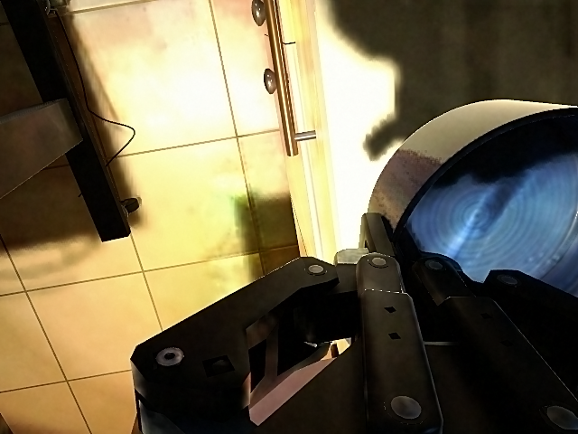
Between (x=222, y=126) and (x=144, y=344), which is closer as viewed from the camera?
(x=144, y=344)

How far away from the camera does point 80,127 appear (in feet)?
3.412

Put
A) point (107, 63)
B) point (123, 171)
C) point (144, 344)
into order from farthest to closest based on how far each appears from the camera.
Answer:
point (123, 171)
point (107, 63)
point (144, 344)

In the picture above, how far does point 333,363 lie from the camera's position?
0.301ft

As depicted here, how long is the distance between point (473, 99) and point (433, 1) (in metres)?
0.062

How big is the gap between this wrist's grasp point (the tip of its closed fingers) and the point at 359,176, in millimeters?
119

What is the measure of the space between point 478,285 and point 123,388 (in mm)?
1609

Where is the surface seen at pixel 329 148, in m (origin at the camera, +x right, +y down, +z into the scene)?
(0.026, -0.044, 0.285)

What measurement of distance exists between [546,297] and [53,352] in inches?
63.03

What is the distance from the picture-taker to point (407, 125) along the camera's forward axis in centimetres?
27.5

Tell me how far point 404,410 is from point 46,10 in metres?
1.157

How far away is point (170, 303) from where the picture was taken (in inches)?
54.65

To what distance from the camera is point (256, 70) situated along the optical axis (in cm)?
113.5

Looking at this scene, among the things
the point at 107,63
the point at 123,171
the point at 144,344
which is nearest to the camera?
the point at 144,344

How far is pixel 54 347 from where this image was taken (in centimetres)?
142.1

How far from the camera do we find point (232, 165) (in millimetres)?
1229

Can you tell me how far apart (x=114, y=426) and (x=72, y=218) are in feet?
2.616

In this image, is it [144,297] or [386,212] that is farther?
[144,297]

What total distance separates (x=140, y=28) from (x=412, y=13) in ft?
3.250

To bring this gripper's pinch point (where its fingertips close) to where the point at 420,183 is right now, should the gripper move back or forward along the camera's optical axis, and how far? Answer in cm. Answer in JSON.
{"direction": "back", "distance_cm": 3.3}

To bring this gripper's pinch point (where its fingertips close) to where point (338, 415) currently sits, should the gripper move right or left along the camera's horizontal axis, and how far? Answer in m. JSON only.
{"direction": "left", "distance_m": 0.025}

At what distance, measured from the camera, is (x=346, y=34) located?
0.825 feet

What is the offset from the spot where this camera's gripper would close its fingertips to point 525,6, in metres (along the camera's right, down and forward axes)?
(0.100, -0.126, 0.081)

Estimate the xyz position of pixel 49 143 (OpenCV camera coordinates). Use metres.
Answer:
(-0.476, -0.146, 0.887)

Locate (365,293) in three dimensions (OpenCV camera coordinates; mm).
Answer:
(18, 18, 103)

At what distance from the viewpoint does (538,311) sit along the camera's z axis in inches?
4.38

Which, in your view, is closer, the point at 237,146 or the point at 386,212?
the point at 386,212
